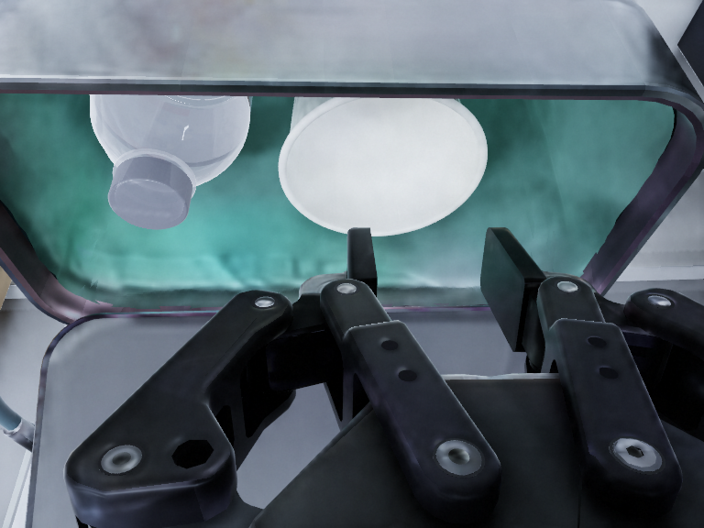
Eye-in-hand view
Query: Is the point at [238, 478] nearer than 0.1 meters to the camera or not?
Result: Nope
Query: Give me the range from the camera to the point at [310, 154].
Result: It's about 0.270 meters away.
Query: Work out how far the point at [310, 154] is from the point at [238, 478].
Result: approx 0.152 meters
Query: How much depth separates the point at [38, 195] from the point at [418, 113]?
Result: That's about 0.077 meters.
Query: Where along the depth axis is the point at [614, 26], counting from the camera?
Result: 0.161 meters, roughly.
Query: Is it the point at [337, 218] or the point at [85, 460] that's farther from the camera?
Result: The point at [337, 218], by depth.
